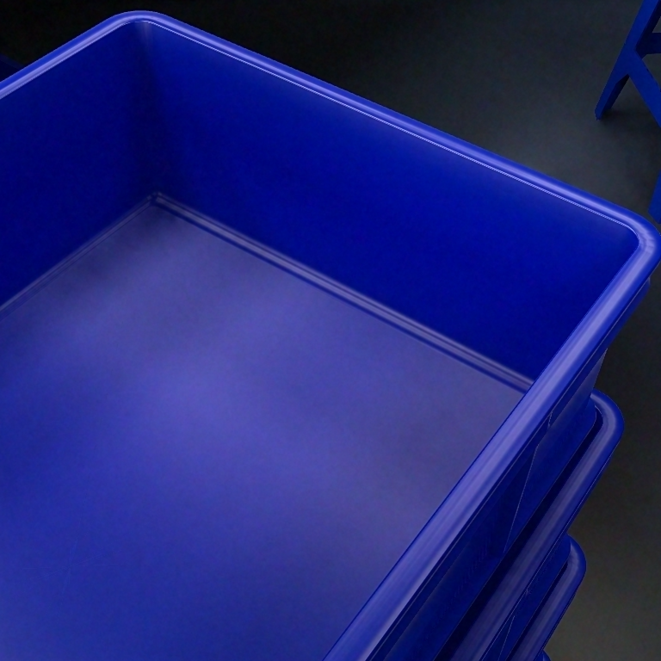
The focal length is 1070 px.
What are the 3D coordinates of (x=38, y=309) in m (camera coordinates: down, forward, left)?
(-0.014, 0.717, 0.195)

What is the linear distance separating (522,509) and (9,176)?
373 mm

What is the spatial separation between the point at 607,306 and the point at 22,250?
388 mm

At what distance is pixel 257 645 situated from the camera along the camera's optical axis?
1.820ft

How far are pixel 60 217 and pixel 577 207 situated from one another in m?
0.349

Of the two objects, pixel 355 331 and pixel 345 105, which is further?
pixel 355 331

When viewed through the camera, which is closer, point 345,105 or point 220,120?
point 345,105

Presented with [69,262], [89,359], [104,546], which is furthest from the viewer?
[69,262]

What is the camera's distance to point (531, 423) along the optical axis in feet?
1.563

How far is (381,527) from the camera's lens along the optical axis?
23.93 inches

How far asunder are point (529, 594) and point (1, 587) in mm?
351

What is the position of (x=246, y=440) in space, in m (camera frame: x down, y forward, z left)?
(0.066, 0.647, 0.051)

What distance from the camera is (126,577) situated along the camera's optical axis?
1.899ft

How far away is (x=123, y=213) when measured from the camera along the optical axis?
30.82 inches

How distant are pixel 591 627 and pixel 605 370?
1.502ft

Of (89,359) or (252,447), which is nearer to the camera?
(252,447)

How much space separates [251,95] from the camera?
0.686m

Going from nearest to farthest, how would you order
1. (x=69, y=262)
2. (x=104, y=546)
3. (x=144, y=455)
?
(x=104, y=546), (x=144, y=455), (x=69, y=262)

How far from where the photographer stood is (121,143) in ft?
2.461

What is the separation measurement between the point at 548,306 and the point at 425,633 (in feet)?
0.694

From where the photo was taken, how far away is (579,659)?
1.352 metres

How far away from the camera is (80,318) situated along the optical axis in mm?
713

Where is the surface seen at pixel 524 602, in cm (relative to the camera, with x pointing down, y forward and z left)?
(18.3, 72.3, -13.1)
